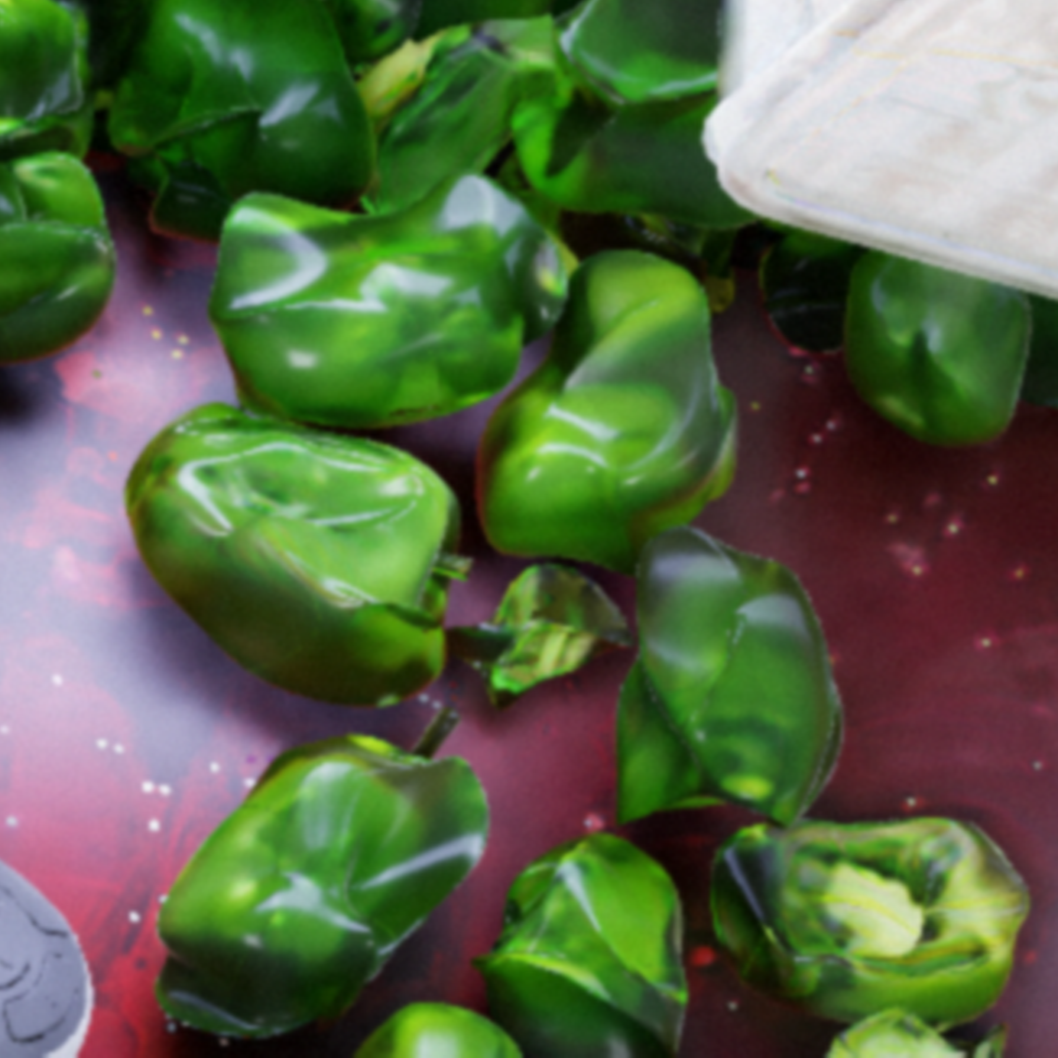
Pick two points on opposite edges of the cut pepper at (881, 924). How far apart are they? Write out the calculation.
Real size ≈ 11.4 cm
Edge pixels: (713, 924), (1022, 924)
Size in pixels = 1022 − 713 = 309 px
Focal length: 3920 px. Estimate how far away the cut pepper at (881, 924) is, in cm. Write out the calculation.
Depth = focal length × real size ÷ size in pixels = 3920 × 11.4 ÷ 309 = 144.6 cm
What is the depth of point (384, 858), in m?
1.311
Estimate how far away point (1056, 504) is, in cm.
153.1
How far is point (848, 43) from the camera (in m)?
1.185
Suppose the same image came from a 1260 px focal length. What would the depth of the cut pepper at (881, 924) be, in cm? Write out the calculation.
Depth = focal length × real size ÷ size in pixels = 1260 × 11.4 ÷ 309 = 46.5 cm
